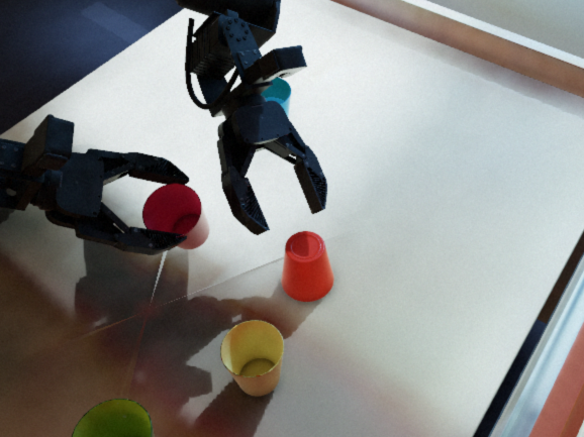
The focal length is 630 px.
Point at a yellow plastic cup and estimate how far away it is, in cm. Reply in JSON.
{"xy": [247, 340], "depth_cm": 79.8}
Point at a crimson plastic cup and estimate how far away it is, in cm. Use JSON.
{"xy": [175, 214], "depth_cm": 86.7}
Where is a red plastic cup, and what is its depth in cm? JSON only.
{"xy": [304, 260], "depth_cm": 83.2}
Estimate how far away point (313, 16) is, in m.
1.308
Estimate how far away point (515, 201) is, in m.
1.011
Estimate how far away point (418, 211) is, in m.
0.994
